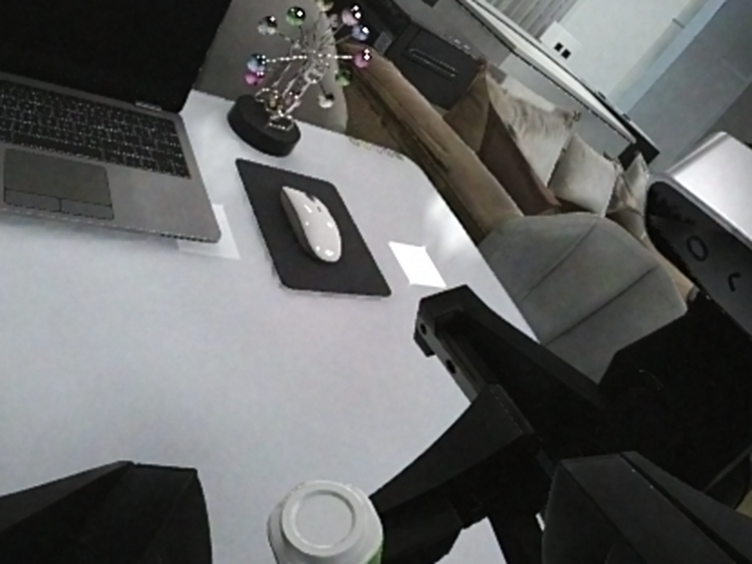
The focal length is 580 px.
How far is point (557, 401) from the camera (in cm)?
14.2
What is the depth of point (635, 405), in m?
0.116
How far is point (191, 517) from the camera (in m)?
0.063
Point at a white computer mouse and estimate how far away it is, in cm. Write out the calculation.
Position in the image: (321, 229)
Edges: (291, 188), (334, 261)
Size in pixels = √((334 - 291)² + (261 - 188)²) = 85 px
True size ≈ 10.0 cm
Distance from the camera = focal length · true size / size in pixels = 580 · 10.0 / 85 = 68.2 cm
